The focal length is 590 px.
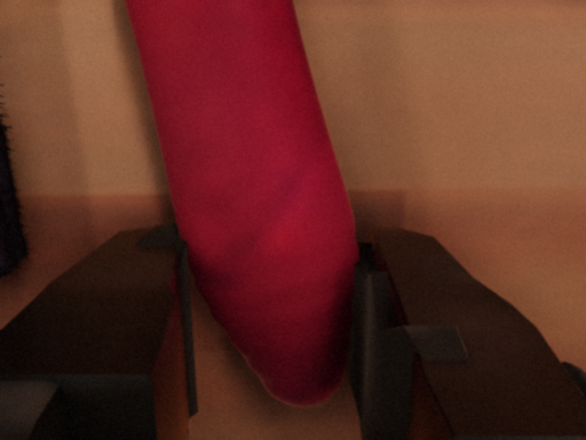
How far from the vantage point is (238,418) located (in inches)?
4.42

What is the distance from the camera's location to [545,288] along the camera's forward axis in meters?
0.104

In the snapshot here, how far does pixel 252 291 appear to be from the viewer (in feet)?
0.255

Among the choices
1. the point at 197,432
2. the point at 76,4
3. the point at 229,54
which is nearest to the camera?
the point at 229,54

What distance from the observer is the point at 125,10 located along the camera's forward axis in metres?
0.087

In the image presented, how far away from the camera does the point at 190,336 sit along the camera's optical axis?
0.082 m

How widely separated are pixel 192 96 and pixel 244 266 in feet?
0.074

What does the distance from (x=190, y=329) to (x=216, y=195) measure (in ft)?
0.069

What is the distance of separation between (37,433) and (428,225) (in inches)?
2.81

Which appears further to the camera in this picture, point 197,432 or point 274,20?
point 197,432

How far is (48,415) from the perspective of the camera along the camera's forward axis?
0.151 feet

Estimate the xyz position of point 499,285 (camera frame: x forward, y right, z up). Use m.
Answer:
(0.104, 0.037, -0.012)

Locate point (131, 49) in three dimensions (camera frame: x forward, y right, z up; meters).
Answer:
(0.089, -0.025, 0.026)

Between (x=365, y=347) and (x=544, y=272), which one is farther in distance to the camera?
(x=544, y=272)

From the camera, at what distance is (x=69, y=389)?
4.9cm

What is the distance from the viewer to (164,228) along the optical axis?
0.084 metres

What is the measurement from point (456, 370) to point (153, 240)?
0.044 m
